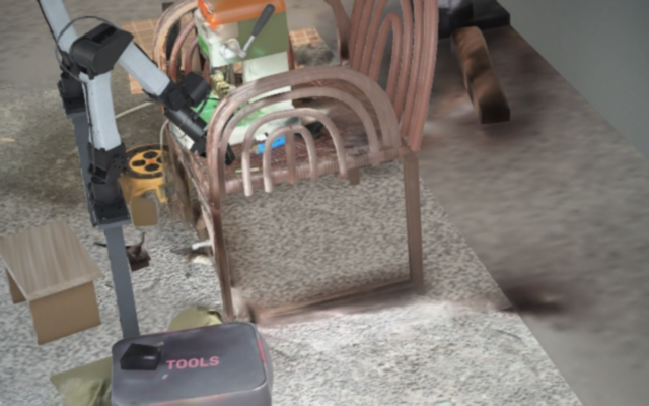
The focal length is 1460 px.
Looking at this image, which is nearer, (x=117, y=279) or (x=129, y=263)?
(x=117, y=279)

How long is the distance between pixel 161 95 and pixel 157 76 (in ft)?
0.164

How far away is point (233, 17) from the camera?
11.879 feet

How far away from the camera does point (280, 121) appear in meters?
3.772

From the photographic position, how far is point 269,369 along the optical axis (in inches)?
133.87

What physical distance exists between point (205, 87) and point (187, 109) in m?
0.072

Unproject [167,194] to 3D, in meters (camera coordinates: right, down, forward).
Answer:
(-0.464, -0.026, 4.330)

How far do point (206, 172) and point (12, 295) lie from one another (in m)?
0.684

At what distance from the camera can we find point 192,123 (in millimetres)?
3573

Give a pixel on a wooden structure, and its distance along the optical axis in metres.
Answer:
[57,285], 3.659 metres

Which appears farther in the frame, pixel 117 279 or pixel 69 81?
pixel 69 81

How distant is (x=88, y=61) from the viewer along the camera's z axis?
3307 mm

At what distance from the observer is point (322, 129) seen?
3747mm

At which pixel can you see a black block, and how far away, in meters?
[154, 354], 3.377 meters

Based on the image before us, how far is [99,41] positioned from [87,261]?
2.076 feet

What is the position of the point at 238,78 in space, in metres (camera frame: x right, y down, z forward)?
(-0.261, -0.378, 4.455)

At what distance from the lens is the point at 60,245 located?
3.816 m

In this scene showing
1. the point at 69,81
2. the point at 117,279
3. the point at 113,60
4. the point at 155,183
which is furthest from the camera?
the point at 155,183

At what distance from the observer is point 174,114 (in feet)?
11.701
